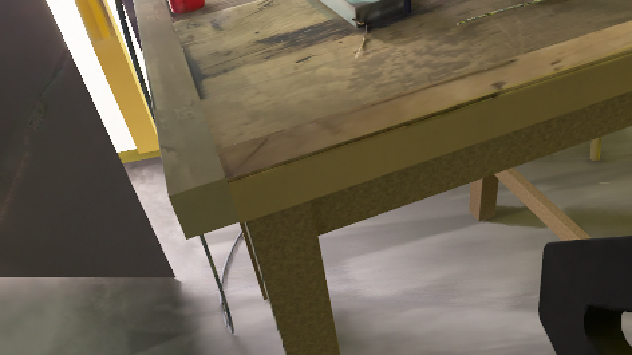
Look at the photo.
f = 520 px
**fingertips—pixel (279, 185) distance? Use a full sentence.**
Pixel (279, 185) is located 7.2 inches from the end effector's fingertips.

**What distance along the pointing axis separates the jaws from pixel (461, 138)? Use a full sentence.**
Moving straight along its axis, the tool tip reaches the level of pixel (461, 138) after 8.3 inches.

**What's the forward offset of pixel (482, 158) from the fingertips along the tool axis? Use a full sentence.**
Moving straight along its axis, the tool tip reaches the level of pixel (482, 158) after 11.4 inches.

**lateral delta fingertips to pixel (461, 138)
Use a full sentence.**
I need to move sideways to line up with pixel (461, 138), and the move is 3.8 inches to the right.

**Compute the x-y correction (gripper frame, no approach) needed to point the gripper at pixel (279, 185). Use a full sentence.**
The in-plane displacement from the gripper axis to pixel (279, 185) amounts to 0.3 inches to the left and 1.0 inches down.

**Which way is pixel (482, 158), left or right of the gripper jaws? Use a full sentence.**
The side of the gripper that pixel (482, 158) is on is the right.

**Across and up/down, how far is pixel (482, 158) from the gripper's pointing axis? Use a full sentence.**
The alignment correction needed for pixel (482, 158) in gripper coordinates is 5.4 inches to the right and 1.1 inches down.

